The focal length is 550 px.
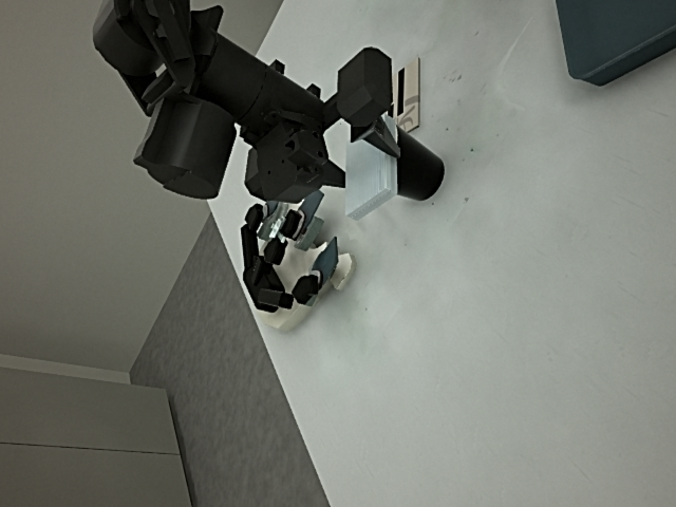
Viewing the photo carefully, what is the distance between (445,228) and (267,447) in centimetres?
169.5

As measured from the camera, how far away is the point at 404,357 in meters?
0.660

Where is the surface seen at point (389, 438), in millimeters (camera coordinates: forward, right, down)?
(643, 60, 217)

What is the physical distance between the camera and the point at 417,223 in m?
0.706

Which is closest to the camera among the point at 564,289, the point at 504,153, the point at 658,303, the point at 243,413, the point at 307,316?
the point at 658,303

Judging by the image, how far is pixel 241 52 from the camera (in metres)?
0.444

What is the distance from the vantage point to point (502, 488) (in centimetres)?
51.5

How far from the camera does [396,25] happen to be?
2.854 feet

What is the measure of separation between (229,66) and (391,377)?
40.9 centimetres

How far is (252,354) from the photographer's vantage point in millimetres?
2395

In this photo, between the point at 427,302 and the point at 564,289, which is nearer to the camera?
the point at 564,289

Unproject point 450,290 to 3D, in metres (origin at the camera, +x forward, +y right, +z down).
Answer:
(0.631, 0.129, 0.043)

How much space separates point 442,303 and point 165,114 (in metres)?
0.373

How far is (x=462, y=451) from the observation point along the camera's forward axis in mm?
560

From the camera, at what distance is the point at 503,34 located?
0.678 metres

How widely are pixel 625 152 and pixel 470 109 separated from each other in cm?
22.1

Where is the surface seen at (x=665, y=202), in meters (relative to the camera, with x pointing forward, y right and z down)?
(0.469, 0.279, -0.044)

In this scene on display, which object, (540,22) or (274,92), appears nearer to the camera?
(274,92)

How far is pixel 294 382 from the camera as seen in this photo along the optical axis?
82.4 centimetres

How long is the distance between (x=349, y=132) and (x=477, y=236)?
1.162 feet

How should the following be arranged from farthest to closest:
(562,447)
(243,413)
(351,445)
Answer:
(243,413), (351,445), (562,447)

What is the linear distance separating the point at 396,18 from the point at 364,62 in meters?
0.485
